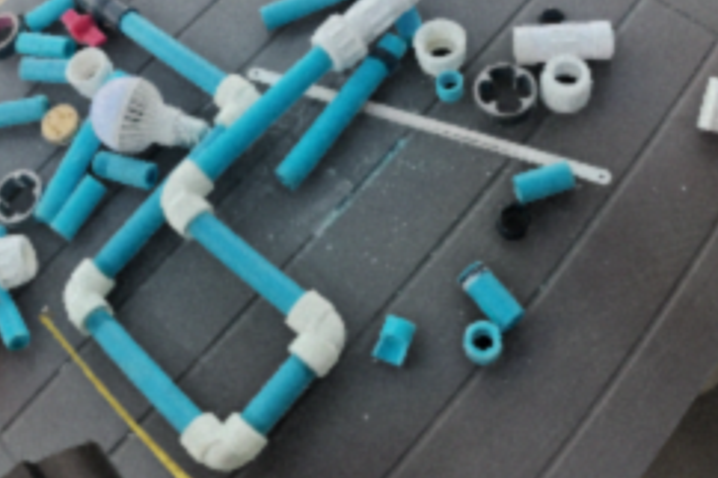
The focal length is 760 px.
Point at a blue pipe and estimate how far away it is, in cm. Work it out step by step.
Location: (292, 164)
Edges: (285, 184), (399, 39)
Apparent size = sqrt((399 - 285)^2 + (184 - 39)^2) = 184 px
Actual size ≈ 15.1 cm
Distance = focal length * actual size / apparent size = 760 * 15.1 / 184 = 62.4 cm
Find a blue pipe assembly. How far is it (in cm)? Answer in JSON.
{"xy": [363, 25], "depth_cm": 59.2}
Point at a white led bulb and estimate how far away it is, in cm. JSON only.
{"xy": [134, 114], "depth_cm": 57.2}
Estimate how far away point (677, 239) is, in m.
0.527
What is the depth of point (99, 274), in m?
0.536
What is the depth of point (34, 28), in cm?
69.0
